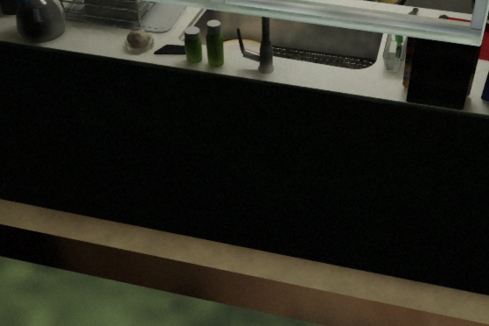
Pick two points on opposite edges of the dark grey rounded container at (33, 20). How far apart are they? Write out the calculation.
Actual span ≈ 16.8 cm
Edge pixels: (15, 16), (62, 15)
Apparent span = sqrt((62 - 15)^2 + (16 - 15)^2) = 47 px
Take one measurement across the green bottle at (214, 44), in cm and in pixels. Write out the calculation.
Actual span ≈ 17.4 cm
Edge pixels: (212, 20), (216, 67)
Apparent span = sqrt((216 - 212)^2 + (67 - 20)^2) = 47 px
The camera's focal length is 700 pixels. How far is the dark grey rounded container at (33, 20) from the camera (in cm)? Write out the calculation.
Distance = focal length * actual span / apparent span = 700 * 16.8 / 47 = 250.2 cm
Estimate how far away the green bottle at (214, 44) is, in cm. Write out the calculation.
Distance = focal length * actual span / apparent span = 700 * 17.4 / 47 = 259.1 cm
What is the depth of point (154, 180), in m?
2.933
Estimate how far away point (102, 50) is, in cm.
260.1
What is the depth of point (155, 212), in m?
3.065
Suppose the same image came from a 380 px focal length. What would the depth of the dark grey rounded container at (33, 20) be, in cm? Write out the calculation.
Distance = focal length * actual span / apparent span = 380 * 16.8 / 47 = 135.8 cm
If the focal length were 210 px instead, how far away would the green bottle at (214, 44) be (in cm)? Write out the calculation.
Distance = focal length * actual span / apparent span = 210 * 17.4 / 47 = 77.7 cm
